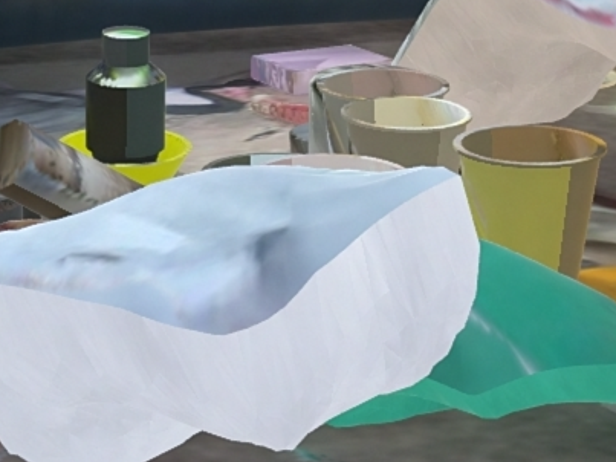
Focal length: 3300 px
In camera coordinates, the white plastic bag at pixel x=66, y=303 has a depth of 1.5 meters.
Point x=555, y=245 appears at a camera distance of 1.9 meters.
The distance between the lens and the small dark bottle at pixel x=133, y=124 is 2.1 meters.
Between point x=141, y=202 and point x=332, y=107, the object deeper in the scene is point x=332, y=107.
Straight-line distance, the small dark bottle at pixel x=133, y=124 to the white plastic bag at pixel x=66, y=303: 0.6 meters.
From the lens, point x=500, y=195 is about 1.9 meters away.
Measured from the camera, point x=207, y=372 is 1.5 meters away.
